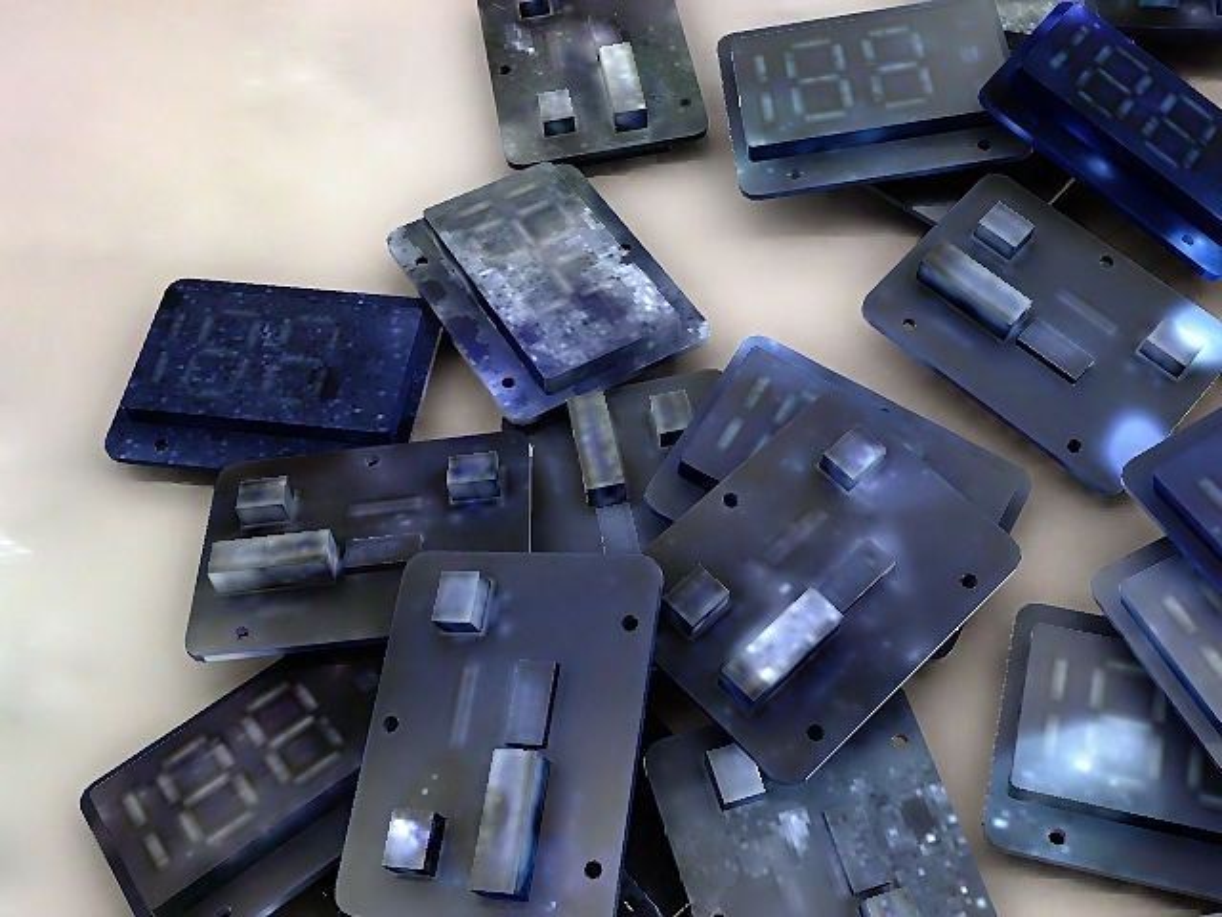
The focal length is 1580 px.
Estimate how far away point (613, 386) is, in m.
0.231
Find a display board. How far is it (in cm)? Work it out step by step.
Pixel: (1018, 277)
Endpoints: (925, 235), (1179, 422)
Apparent span = sqrt((1179 - 925)^2 + (422 - 235)^2) = 315 px
Physical span: about 4.4 cm
Depth = focal length * physical span / apparent span = 1580 * 4.4 / 315 = 22.1 cm
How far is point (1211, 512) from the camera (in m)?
0.182
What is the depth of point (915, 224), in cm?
24.3
